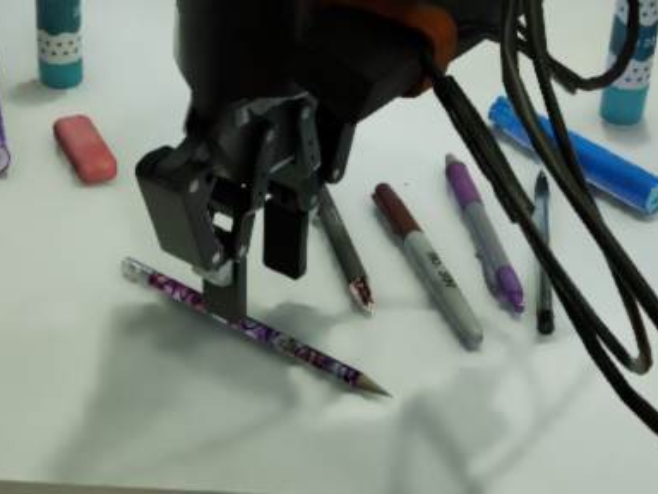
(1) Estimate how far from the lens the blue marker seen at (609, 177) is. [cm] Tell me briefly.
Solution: 101.5 centimetres or so.
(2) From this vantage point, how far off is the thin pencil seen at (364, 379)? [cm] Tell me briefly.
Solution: I'd estimate 87.2 centimetres.
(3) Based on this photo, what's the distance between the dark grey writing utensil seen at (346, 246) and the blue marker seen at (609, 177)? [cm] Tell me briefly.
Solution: approx 16.0 centimetres
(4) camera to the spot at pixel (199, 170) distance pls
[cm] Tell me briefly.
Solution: The spot at pixel (199, 170) sits about 79.3 centimetres away.
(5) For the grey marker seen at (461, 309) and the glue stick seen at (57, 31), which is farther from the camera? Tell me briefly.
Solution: The more distant is the glue stick.
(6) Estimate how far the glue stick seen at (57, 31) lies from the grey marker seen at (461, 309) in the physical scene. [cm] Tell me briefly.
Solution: Straight line: 30.9 centimetres.
